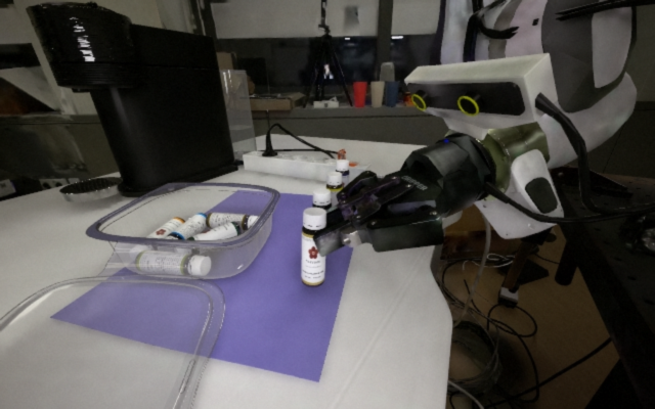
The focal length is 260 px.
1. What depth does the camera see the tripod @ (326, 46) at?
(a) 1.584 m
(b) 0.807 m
a
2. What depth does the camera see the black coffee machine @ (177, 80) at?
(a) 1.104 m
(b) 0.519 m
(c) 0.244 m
b
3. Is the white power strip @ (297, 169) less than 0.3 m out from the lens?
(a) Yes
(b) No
b
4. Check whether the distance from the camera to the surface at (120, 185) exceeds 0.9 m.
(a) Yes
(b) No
b
